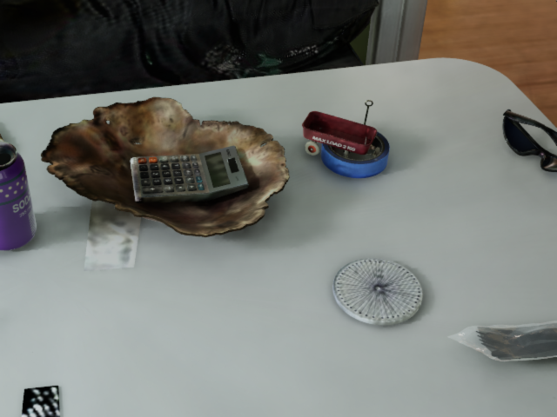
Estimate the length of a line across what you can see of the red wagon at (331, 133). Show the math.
Physical span ~ 9.7 cm
Edge pixels: (306, 138), (375, 127)
Apparent span = sqrt((375 - 306)**2 + (138 - 127)**2) = 70 px
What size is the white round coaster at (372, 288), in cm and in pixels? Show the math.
Physical span ~ 10.4 cm
Edge pixels: (332, 291), (422, 291)
Apparent span = 422 - 332 = 90 px
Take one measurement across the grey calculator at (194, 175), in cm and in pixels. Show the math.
Physical span ~ 14.1 cm
Edge pixels: (133, 183), (243, 170)
Apparent span = sqrt((243 - 133)**2 + (183 - 170)**2) = 111 px
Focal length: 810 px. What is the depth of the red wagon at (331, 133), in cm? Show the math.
Distance = focal length * physical span / apparent span = 810 * 9.7 / 70 = 112.2 cm
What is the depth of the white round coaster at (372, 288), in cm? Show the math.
Distance = focal length * physical span / apparent span = 810 * 10.4 / 90 = 93.6 cm
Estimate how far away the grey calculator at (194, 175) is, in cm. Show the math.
Distance = focal length * physical span / apparent span = 810 * 14.1 / 111 = 102.9 cm
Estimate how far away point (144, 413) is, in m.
0.798
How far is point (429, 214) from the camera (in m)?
1.057
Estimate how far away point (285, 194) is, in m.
1.075
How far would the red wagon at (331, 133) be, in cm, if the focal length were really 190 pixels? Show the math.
Distance = focal length * physical span / apparent span = 190 * 9.7 / 70 = 26.3 cm
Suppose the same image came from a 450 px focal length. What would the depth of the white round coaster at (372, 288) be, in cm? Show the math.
Distance = focal length * physical span / apparent span = 450 * 10.4 / 90 = 52.0 cm
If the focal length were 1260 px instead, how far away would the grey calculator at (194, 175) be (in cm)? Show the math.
Distance = focal length * physical span / apparent span = 1260 * 14.1 / 111 = 160.1 cm
